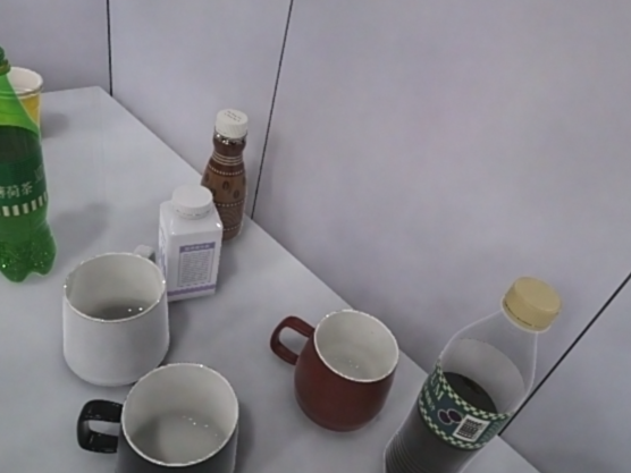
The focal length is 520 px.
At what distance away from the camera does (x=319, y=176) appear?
1.920 ft

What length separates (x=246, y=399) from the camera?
49.3 centimetres

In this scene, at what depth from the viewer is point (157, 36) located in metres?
0.725

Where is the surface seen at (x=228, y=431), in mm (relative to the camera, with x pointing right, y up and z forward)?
(-72, -163, 434)

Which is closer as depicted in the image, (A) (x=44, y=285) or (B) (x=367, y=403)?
(B) (x=367, y=403)

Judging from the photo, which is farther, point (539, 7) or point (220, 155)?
point (220, 155)

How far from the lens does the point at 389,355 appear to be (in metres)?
0.491

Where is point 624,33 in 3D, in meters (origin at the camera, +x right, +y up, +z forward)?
(0.203, 0.134, 0.335)

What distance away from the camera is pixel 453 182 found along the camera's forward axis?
0.464 meters

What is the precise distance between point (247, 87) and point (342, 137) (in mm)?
158

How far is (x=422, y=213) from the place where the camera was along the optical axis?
50.0 centimetres

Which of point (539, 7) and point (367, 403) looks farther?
point (367, 403)

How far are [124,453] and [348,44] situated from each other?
398mm

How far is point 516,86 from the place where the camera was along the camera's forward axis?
0.394 m

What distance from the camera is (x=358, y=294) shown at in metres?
0.606

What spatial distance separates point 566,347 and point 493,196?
5.74 inches

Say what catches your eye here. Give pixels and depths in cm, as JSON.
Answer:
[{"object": "brown drink bottle", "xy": [229, 165], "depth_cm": 58.3}, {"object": "dark drink bottle", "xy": [436, 441], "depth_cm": 38.1}, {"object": "white yogurt bottle", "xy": [185, 216], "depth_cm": 50.4}, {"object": "green drink bottle", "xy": [10, 172], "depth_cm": 44.7}, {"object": "white cup", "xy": [111, 352], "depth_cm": 44.1}, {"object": "black cup", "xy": [192, 422], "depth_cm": 45.8}]

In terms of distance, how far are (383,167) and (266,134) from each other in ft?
0.602
